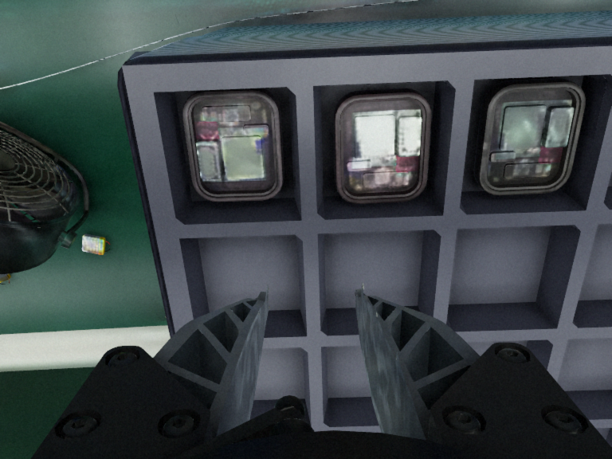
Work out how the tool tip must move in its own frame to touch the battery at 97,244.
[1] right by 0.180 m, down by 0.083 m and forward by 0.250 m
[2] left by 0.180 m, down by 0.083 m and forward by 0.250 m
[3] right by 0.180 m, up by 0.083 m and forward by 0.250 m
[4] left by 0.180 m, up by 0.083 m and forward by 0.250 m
2
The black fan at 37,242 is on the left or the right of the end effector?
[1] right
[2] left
2
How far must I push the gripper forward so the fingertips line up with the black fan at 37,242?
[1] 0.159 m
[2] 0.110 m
1
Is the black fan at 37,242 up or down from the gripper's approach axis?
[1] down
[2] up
1
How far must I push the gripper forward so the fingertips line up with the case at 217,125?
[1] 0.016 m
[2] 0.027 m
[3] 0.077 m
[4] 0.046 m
4
